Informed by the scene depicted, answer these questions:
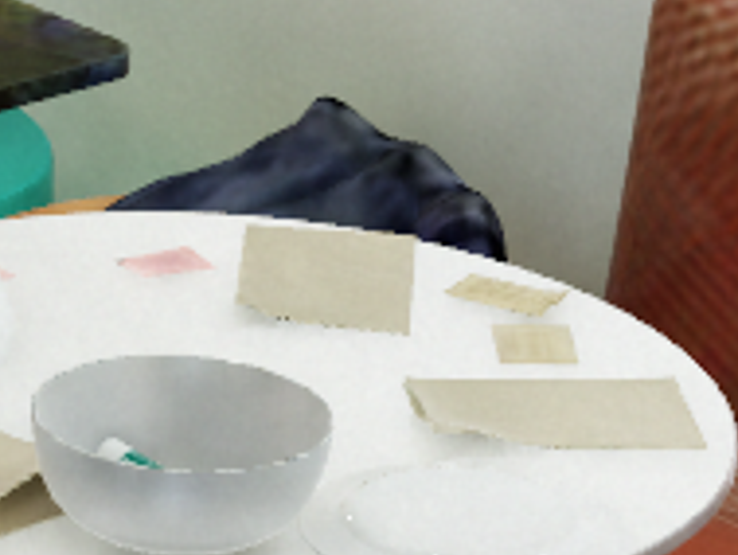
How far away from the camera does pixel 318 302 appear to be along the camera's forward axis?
408.4 centimetres

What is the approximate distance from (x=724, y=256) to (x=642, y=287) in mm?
79

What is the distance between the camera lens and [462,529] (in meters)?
3.76

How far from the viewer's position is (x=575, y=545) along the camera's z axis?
3.75 meters

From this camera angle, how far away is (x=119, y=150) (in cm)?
538.5

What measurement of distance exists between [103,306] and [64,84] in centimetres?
32.2

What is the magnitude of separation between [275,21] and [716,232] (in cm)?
68.5

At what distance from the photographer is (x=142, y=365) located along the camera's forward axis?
3815 mm

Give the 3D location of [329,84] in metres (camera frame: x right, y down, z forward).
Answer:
(-0.030, -0.150, 5.201)

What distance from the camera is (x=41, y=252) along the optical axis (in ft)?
13.59

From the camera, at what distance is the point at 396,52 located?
5.14 metres

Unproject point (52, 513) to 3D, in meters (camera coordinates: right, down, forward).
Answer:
(-0.177, 0.132, 3.760)

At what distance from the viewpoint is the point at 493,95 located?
5.08m

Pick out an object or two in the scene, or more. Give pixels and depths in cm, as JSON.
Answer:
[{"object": "grey bowl", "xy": [244, 470], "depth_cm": 367.1}, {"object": "white round plate", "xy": [501, 517], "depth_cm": 377.9}, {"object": "brown paper", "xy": [372, 291], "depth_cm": 411.7}, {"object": "small tan sugar sachet", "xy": [478, 283], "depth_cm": 413.8}]
